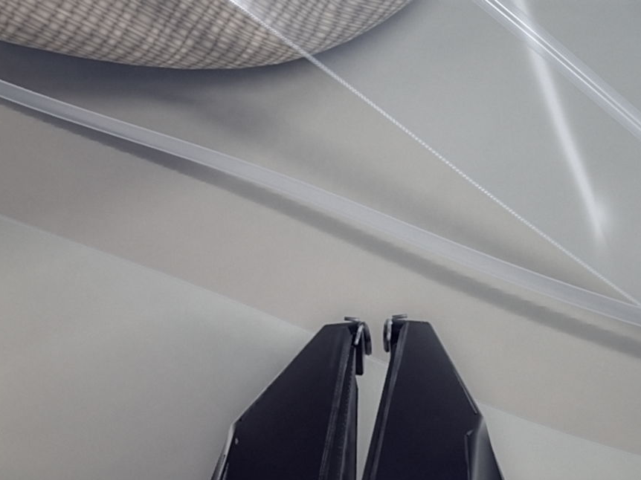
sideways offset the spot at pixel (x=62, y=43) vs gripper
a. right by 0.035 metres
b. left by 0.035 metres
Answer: b
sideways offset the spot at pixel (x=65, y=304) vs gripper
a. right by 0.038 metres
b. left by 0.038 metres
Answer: b
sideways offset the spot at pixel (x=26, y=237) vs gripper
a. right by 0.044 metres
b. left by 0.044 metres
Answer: b
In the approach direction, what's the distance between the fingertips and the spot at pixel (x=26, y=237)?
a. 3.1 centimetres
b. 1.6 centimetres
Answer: a
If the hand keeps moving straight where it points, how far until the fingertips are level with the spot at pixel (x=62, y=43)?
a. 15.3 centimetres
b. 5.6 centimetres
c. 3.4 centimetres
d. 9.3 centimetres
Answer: c
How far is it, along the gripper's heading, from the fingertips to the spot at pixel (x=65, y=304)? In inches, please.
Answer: 0.9 inches.
